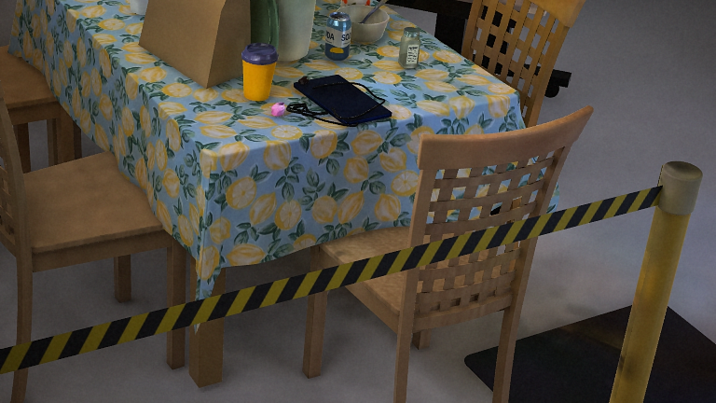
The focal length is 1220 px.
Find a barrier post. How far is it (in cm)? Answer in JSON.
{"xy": [669, 209], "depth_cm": 218.0}
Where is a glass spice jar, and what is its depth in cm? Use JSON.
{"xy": [408, 50], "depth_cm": 317.8}
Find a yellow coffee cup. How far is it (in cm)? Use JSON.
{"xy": [252, 78], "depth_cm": 291.8}
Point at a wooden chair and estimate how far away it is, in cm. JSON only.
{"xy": [566, 11], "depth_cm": 327.1}
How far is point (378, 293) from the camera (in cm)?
282.8
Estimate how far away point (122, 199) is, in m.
3.06
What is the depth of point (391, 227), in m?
3.08
